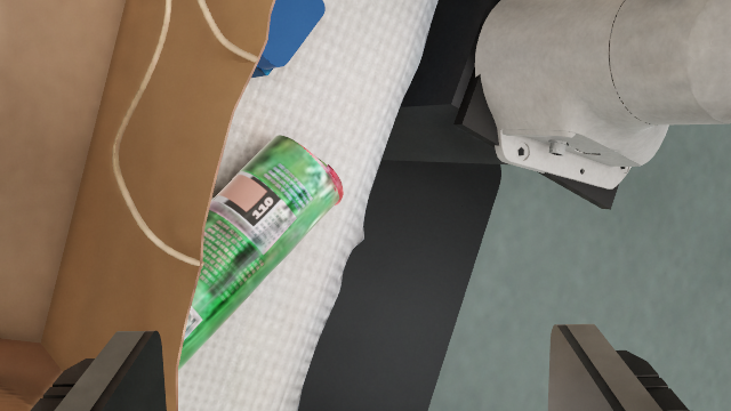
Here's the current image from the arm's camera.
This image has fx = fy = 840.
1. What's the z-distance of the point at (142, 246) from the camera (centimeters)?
41.2 centimetres.
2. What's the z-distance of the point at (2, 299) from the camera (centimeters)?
55.4 centimetres.
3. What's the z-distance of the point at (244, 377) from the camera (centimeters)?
65.0 centimetres.
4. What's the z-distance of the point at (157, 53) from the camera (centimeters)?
35.6 centimetres.
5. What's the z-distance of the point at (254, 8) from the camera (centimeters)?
35.9 centimetres.
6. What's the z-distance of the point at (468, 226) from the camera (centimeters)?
147.5 centimetres.
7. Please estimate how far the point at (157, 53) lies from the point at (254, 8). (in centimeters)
4.5 centimetres.
